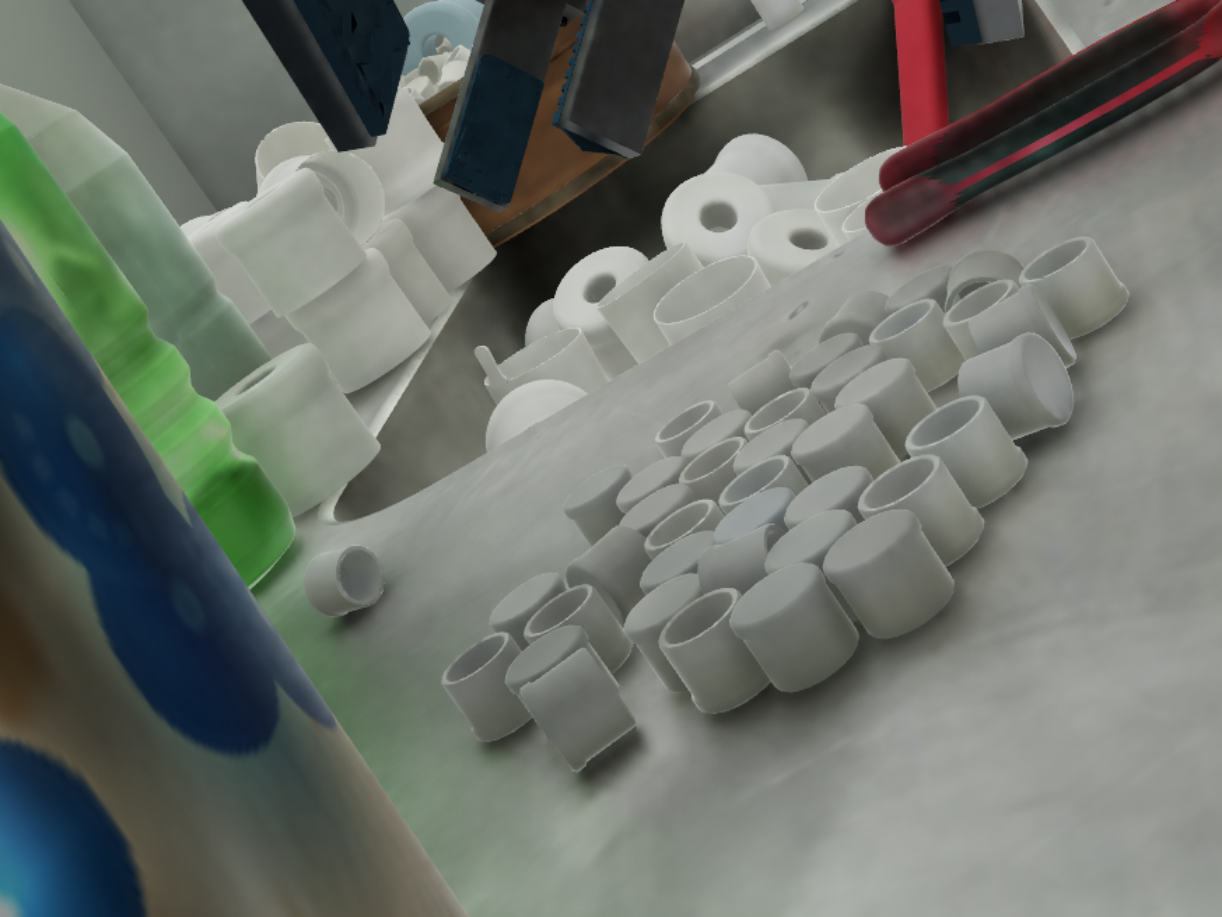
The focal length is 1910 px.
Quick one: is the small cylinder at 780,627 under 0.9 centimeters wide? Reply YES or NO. NO
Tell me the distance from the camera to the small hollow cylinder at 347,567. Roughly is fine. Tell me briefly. Its depth is about 61 centimeters.
